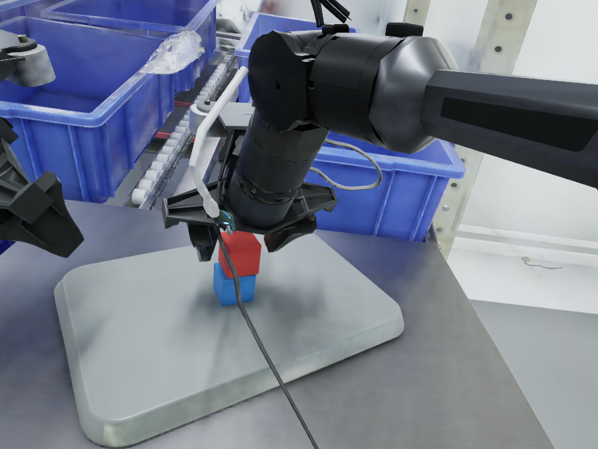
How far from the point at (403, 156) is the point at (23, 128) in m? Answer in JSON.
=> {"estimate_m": 0.710}
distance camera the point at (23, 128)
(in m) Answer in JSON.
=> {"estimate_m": 0.636}
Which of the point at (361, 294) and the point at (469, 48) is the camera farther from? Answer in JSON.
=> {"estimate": "point at (469, 48)"}
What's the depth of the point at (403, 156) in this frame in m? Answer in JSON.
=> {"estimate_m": 0.945}
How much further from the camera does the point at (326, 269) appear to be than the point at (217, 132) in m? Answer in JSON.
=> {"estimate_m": 0.171}
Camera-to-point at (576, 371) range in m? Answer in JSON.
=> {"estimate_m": 1.632}
